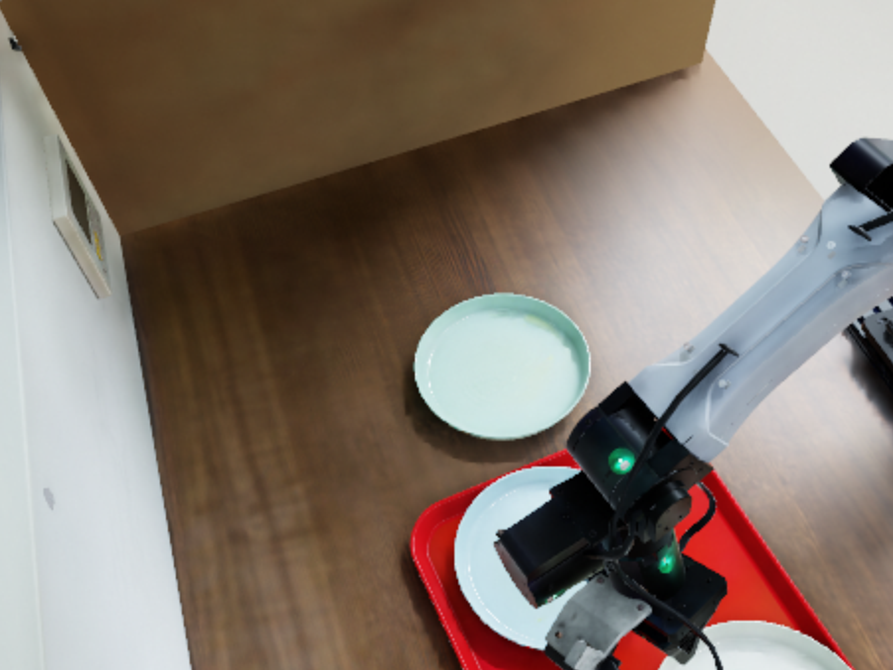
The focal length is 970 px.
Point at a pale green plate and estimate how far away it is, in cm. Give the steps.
Location: (542, 374)
Endpoints: (414, 367), (590, 367)
Size in pixels = 590 - 414 = 176 px
True size ≈ 18.5 cm
Distance from the camera = focal length * true size / size in pixels = 970 * 18.5 / 176 = 102.0 cm
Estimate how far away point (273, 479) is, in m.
1.023
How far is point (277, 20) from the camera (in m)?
1.047
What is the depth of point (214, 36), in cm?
104.3
